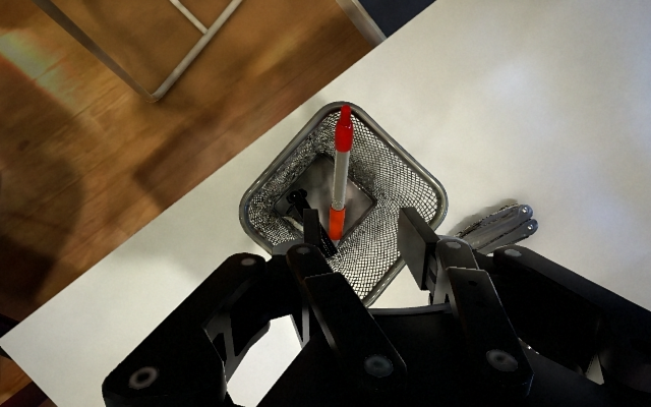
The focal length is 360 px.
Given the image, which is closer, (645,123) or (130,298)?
(130,298)

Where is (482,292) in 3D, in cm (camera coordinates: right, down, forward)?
(4.1, 2.3, 9.5)

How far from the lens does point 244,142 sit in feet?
3.366

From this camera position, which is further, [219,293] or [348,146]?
[348,146]

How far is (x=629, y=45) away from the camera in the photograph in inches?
13.89

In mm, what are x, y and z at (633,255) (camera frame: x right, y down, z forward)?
(306, 52, 357)

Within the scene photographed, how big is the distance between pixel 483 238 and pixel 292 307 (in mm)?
247

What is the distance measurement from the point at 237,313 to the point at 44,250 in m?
1.119

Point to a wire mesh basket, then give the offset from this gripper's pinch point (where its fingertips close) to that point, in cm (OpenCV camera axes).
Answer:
(320, 192), offset (-1.9, -2.1, 14.2)

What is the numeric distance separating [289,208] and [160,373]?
22.8cm

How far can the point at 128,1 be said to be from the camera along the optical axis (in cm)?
98.1

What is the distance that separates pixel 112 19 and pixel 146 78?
179 mm

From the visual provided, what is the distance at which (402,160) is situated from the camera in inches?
8.48

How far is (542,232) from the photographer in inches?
13.57

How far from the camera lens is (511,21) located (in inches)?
13.27

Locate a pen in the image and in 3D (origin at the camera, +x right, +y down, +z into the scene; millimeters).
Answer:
(335,231), at (8, 22, 288)

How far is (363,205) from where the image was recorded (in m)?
0.319

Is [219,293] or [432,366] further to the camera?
[219,293]

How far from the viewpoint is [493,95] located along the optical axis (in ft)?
1.103
